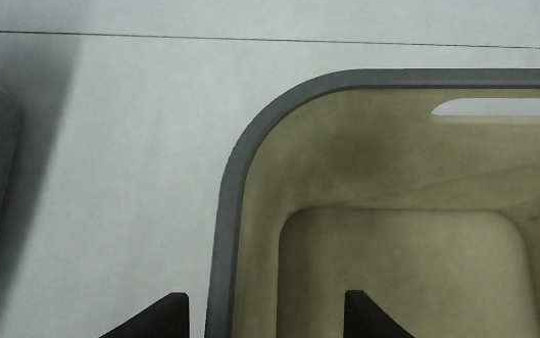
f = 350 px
estimated depth of the surface at (341, 17)	39 cm
the surface at (450, 117) z distance from camera	16 cm
the surface at (484, 202) vs the surface at (325, 66) closest	the surface at (484, 202)
the surface at (80, 121) observed depth	36 cm
the surface at (49, 333) depth estimate	31 cm
Distance (the surface at (484, 202), the surface at (49, 333))	37 cm
distance camera to the surface at (438, 246)	30 cm
